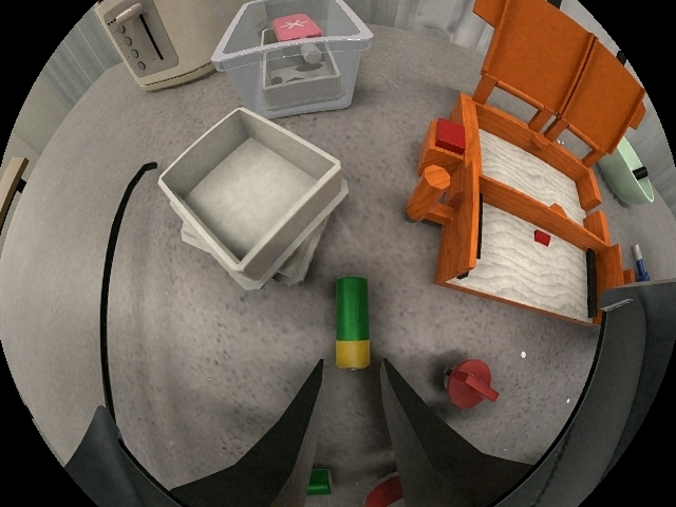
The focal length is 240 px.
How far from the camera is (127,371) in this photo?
0.11 meters

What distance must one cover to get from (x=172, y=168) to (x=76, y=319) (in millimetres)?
184

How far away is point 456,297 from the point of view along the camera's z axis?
0.13 meters

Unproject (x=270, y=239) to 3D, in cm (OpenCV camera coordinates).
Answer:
(-2.4, -0.5, 8.3)

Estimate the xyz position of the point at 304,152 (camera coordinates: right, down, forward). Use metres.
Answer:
(-0.015, -0.045, 0.100)

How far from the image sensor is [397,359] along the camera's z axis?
0.387 feet

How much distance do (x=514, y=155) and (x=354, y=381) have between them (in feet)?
0.68

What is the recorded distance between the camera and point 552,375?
109mm

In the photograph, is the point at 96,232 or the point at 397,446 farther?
the point at 96,232

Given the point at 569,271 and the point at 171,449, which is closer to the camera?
the point at 171,449

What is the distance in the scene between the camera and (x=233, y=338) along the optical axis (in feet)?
0.40

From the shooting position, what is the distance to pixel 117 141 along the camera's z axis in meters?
0.17

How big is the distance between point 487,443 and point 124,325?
260 millimetres

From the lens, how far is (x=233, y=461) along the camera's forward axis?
0.317 ft

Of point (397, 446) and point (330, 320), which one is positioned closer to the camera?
point (397, 446)

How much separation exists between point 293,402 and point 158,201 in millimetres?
172

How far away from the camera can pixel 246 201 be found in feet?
0.37
